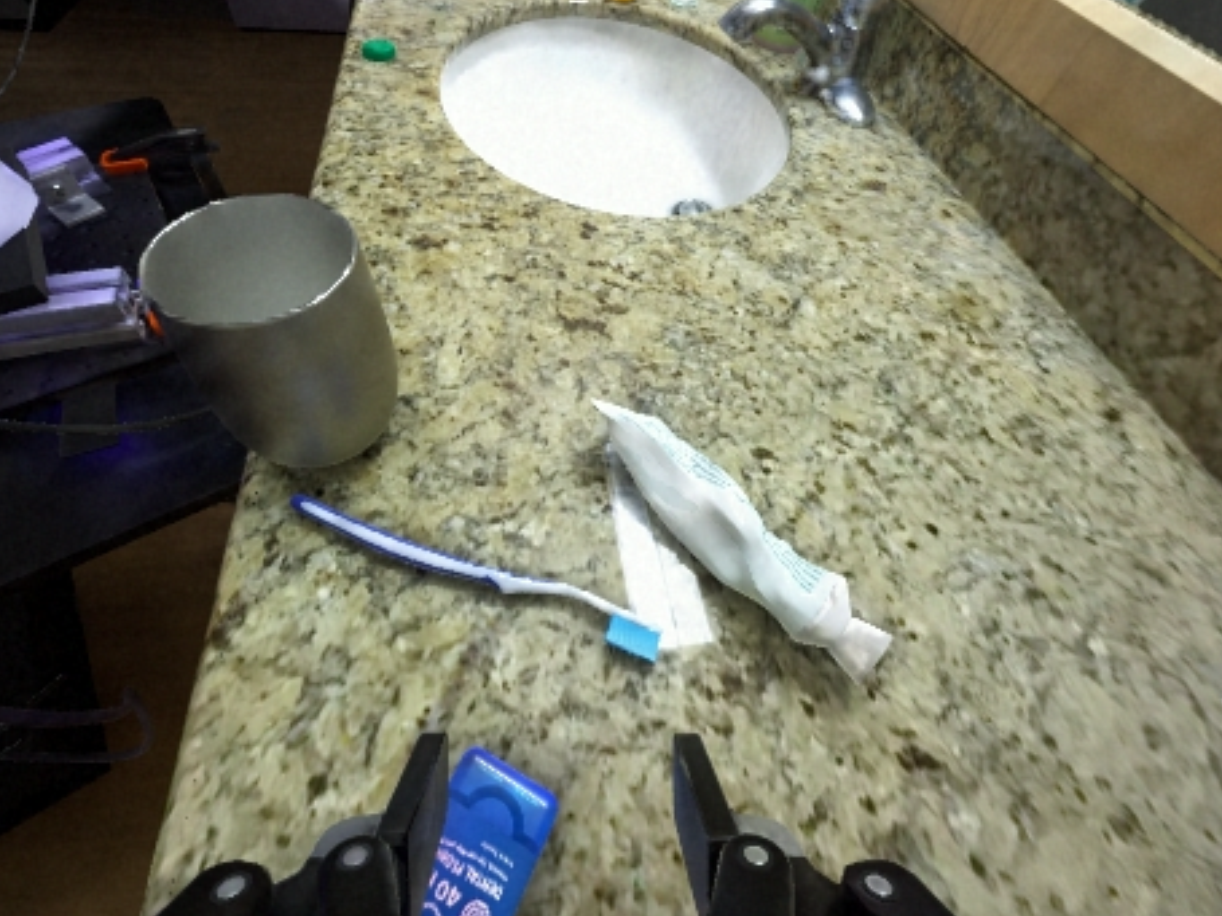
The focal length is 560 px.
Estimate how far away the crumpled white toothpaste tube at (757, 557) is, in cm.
23.8
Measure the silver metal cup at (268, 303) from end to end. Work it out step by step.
Actual size ≈ 12.4 cm
Edge pixels: (217, 201), (346, 459)
Apparent size = √((346 − 217)² + (459 − 201)²) = 288 px
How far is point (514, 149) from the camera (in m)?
0.675
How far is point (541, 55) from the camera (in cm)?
71.6
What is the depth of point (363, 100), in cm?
50.1
